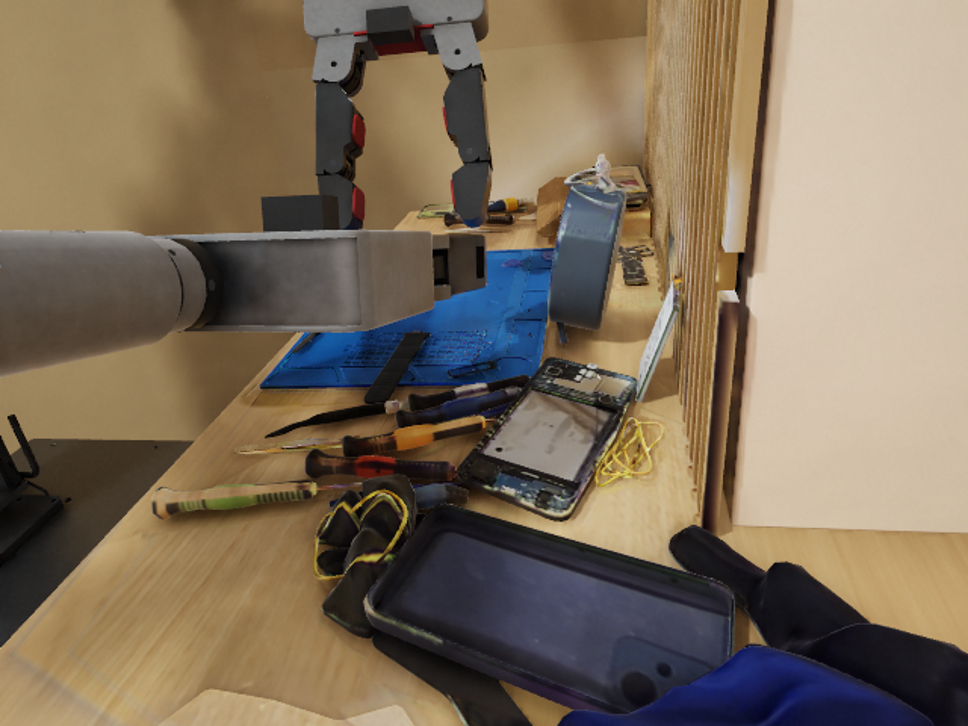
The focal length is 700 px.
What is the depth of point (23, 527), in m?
0.98
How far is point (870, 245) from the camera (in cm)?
29.5
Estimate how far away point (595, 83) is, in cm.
102.3
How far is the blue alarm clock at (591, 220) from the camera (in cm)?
54.7
